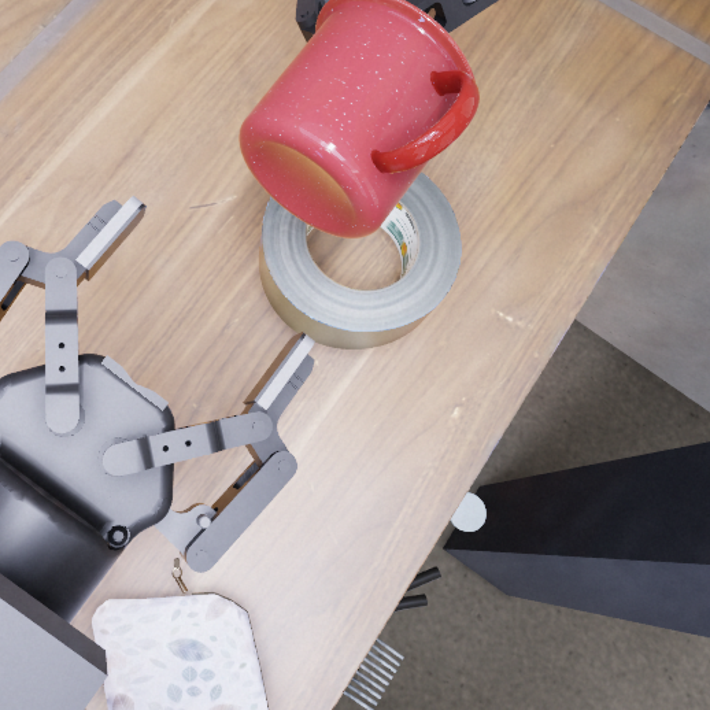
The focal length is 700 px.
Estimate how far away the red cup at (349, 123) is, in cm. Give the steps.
Real size ≈ 10.9 cm
Edge pixels: (283, 206), (433, 19)
Apparent size = √((433 − 283)² + (206 − 19)²) = 240 px
Distance = focal length × real size ÷ apparent size = 700 × 10.9 ÷ 240 = 31.8 cm
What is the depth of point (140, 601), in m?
0.449
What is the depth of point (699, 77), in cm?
60.6
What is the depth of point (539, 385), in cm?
141.6
